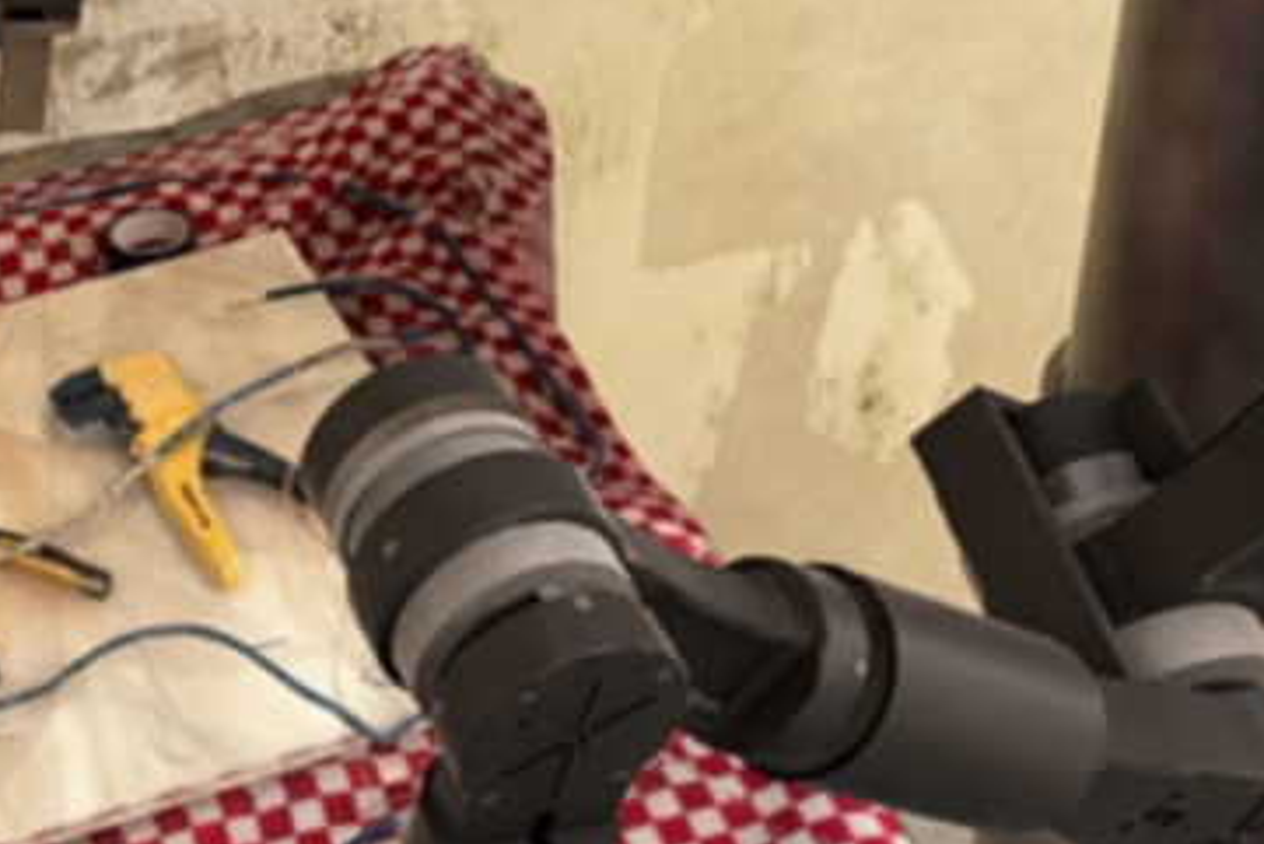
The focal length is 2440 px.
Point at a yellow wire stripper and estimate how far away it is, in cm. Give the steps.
Pixel: (131, 411)
Endpoints: (67, 441), (178, 370)
Size in pixels = √((178 - 67)² + (441 - 370)²) = 132 px
Physical size ≈ 6.5 cm
Distance = focal length · physical size / size in pixels = 2440 · 6.5 / 132 = 120.2 cm
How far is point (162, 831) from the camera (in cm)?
101.5
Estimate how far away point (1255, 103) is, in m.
1.01
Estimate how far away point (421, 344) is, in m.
1.21
